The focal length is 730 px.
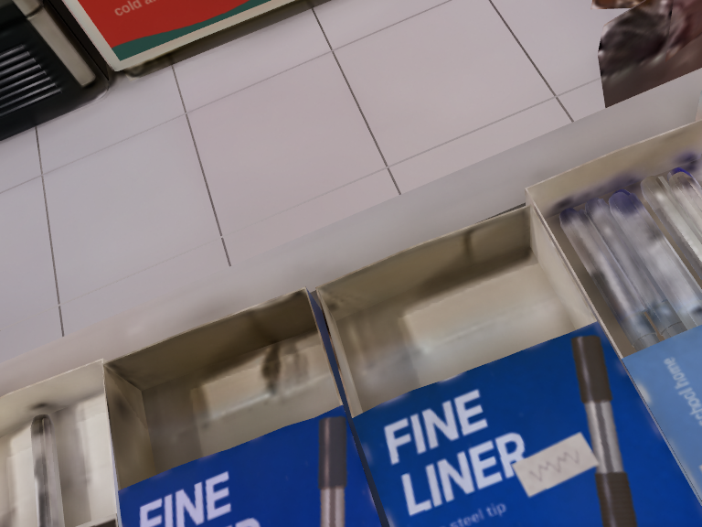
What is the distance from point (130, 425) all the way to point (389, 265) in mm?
104

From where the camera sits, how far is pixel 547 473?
196 millimetres

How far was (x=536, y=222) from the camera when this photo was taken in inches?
9.43

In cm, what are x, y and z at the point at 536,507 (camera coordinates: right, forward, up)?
(4.9, 19.3, -6.4)

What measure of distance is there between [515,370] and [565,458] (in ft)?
0.092

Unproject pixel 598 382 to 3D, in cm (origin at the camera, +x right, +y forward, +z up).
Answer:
(7.0, 20.6, -3.4)

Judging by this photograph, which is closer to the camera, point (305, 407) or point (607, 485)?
point (607, 485)

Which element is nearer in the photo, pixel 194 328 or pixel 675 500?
pixel 675 500

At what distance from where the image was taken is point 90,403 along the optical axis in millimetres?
272

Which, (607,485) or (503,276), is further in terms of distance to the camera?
(503,276)

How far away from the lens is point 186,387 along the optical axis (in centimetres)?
26.5

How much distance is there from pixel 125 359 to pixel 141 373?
0.013 m

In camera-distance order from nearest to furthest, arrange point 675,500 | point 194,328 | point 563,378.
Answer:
point 675,500, point 563,378, point 194,328

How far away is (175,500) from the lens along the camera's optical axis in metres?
0.217

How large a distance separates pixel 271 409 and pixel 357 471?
5.5 centimetres

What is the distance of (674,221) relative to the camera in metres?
0.242

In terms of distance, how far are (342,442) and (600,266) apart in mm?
102

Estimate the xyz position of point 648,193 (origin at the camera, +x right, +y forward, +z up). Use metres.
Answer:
(0.102, 0.251, 0.024)

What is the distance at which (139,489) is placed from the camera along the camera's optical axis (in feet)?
0.727

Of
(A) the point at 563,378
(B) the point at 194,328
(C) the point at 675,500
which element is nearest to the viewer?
(C) the point at 675,500

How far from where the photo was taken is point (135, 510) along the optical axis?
8.61 inches

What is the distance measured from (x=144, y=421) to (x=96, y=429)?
0.020 m

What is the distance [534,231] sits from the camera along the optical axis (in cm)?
24.6
